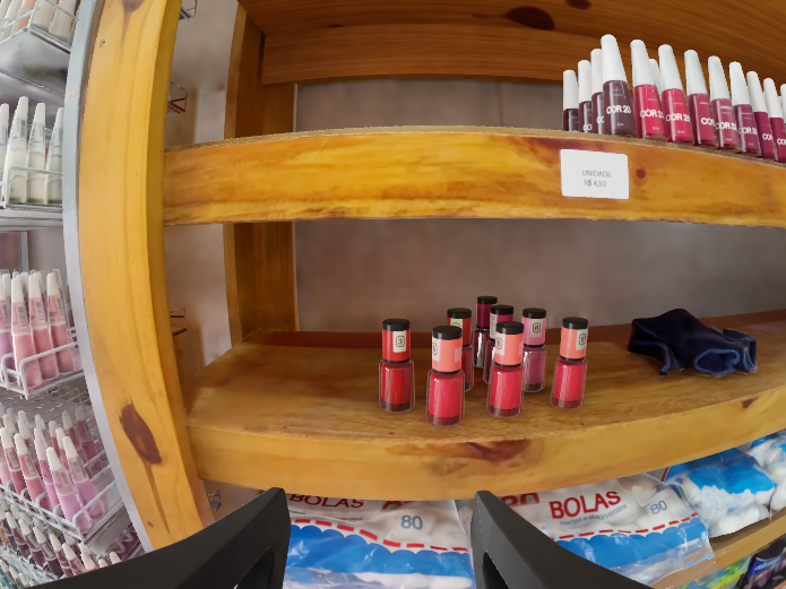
Q1. Which of the red nail polish bottle located at 451,389 and the navy blue cloth located at 707,352 sits nearer to my fingertips?
A1. The red nail polish bottle.

Q2. Which of the spot at 609,362 and the spot at 343,522 sits nearer to my fingertips?
A2. The spot at 343,522.

Q3. Which of the spot at 595,469 and the white bottle located at 57,154 sits nearer to my fingertips?
A3. The spot at 595,469.

